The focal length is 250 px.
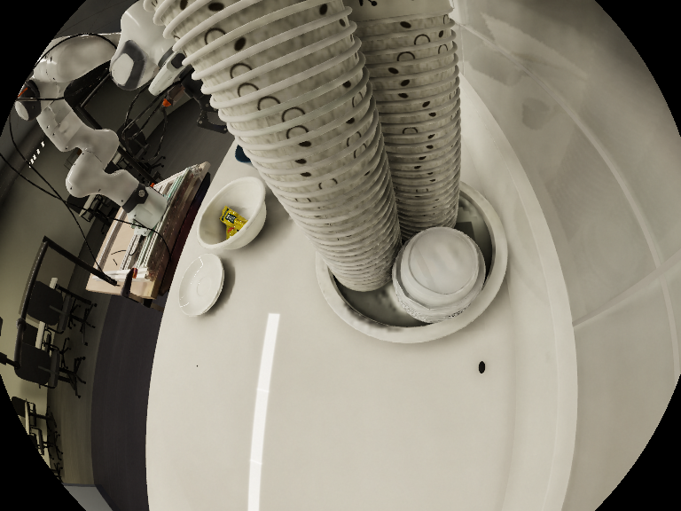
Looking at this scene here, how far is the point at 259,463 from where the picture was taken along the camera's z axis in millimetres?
232

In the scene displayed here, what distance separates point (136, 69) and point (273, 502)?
66.8 centimetres

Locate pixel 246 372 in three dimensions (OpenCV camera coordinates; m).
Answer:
(-0.131, 0.162, 0.302)

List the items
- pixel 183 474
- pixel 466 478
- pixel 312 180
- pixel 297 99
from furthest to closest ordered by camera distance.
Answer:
1. pixel 183 474
2. pixel 466 478
3. pixel 312 180
4. pixel 297 99

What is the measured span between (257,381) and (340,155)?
30.0cm

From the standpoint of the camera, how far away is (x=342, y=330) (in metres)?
0.291

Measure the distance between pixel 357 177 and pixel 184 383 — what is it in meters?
0.418

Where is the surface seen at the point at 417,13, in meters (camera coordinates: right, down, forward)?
(0.041, -0.130, 0.084)

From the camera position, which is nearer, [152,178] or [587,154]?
[587,154]

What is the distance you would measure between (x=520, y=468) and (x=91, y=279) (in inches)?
71.94

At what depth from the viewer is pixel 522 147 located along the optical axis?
18.9cm

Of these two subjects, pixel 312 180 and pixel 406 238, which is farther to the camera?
pixel 406 238

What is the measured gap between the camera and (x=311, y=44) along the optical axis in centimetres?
7.1

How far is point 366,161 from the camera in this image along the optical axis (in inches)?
5.39

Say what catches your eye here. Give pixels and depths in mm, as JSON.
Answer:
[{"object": "yellow sachet", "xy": [227, 215], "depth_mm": 433}, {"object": "white bowl", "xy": [210, 234], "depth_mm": 418}, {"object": "small white dish", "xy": [194, 297], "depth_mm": 391}]

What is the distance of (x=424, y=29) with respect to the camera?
9.2 cm

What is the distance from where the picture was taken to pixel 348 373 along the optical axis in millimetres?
265

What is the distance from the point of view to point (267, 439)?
0.813 feet
